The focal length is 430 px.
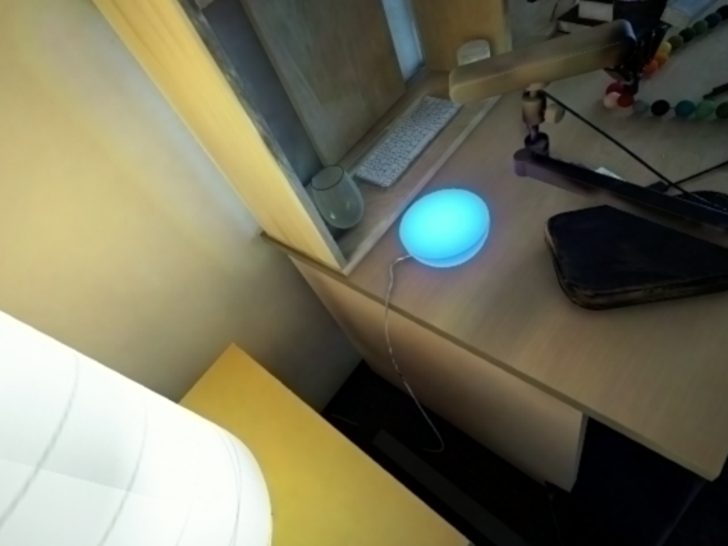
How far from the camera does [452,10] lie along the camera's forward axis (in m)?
0.925

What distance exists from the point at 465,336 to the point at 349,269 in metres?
0.249

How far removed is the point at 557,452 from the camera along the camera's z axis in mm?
836

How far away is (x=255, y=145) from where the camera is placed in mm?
590

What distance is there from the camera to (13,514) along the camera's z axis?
23.4 cm

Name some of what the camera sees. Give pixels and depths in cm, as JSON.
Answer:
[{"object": "white keyboard", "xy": [393, 156], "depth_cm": 91.4}, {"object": "book", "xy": [589, 5], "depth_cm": 94.7}, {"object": "glass container", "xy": [339, 189], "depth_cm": 75.8}, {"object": "glowing lamp", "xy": [438, 224], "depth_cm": 69.0}]

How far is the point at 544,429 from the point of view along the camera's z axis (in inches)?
30.67

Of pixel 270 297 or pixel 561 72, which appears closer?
pixel 561 72

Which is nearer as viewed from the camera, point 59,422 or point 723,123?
point 59,422

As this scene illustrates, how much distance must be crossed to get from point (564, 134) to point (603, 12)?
340 mm

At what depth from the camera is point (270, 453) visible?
2.196ft

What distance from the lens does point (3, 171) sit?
580mm

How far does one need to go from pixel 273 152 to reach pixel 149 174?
0.949ft

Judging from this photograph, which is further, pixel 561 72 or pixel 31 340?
pixel 561 72

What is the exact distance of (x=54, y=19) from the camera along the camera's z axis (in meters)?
0.562

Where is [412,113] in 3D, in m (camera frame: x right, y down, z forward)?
(0.110, -0.365, 0.980)

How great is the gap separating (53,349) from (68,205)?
44.1 cm

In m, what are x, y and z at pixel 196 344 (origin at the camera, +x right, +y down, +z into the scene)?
(-0.371, 0.158, 0.933)
